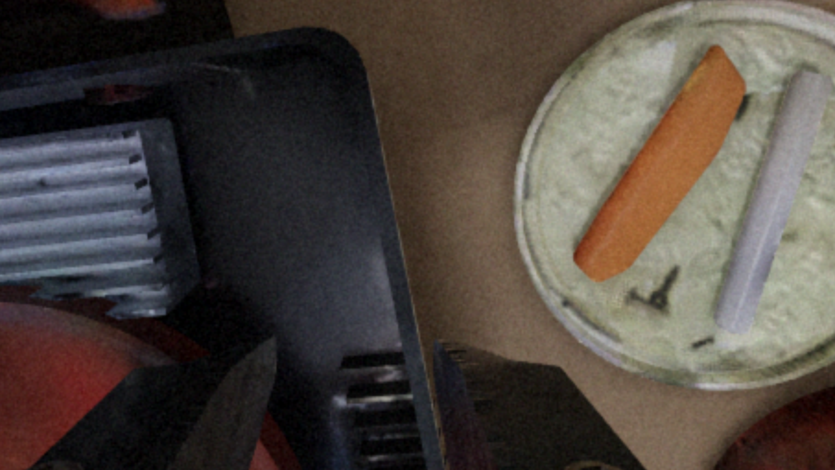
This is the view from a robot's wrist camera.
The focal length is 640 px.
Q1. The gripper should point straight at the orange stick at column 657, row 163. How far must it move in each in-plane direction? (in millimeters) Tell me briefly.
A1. It needs 106 millimetres right and 29 millimetres up.

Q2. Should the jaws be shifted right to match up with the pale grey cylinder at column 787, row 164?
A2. Yes

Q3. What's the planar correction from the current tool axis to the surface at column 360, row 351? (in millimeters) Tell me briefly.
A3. Move 1 millimetre left and 29 millimetres down.

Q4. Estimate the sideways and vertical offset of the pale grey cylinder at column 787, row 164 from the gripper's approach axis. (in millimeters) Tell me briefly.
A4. You'd move 151 millimetres right and 28 millimetres up.

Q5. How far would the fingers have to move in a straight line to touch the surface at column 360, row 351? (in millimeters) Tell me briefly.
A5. About 92 millimetres straight-line.

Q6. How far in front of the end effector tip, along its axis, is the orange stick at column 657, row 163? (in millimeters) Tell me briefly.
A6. Roughly 119 millimetres.

